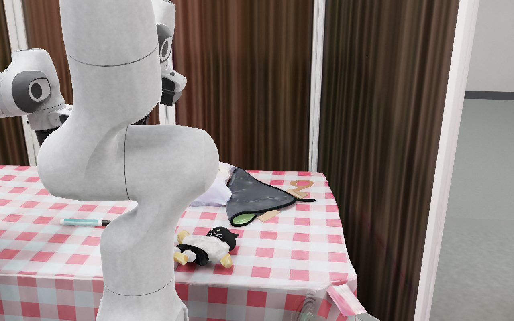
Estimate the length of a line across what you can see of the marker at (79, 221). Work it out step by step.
True size ≈ 10.5 cm
Endpoints: (59, 221), (101, 223)
Size in pixels = √((101 - 59)² + (223 - 221)²) = 42 px
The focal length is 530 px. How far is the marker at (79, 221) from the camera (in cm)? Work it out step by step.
Depth = focal length × true size / size in pixels = 530 × 10.5 / 42 = 132.5 cm
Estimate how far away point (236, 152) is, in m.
1.938
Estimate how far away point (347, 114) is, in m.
1.796
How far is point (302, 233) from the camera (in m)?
1.297
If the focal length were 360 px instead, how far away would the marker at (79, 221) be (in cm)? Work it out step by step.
Depth = focal length × true size / size in pixels = 360 × 10.5 / 42 = 90.0 cm
